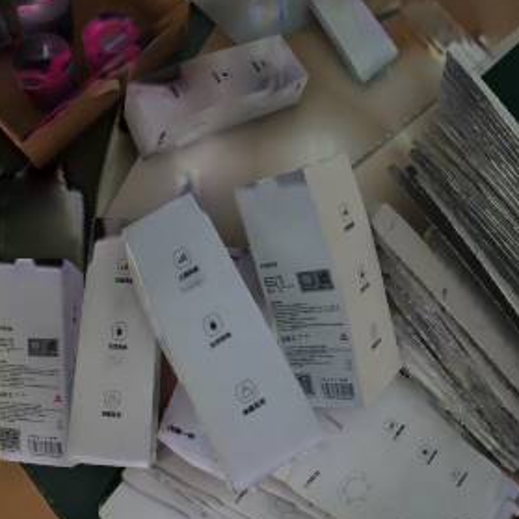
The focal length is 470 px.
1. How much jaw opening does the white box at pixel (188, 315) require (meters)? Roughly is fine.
0.06
